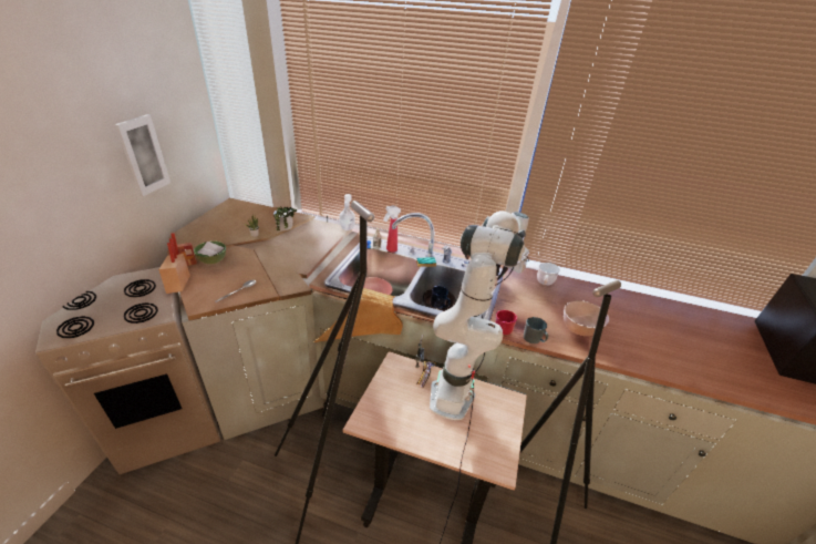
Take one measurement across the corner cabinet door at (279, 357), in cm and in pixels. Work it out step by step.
True size ≈ 34.5 cm
Opposite edges: (243, 367), (308, 351)
Apparent size = √((308 − 243)² + (367 − 351)²) = 67 px
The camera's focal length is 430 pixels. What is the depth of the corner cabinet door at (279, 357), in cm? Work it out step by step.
Distance = focal length × true size / apparent size = 430 × 34.5 / 67 = 221.4 cm
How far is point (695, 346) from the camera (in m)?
1.90
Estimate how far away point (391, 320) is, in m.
2.02
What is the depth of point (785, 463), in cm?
172.1
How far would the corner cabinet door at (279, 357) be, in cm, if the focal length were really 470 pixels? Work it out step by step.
Distance = focal length × true size / apparent size = 470 × 34.5 / 67 = 242.0 cm
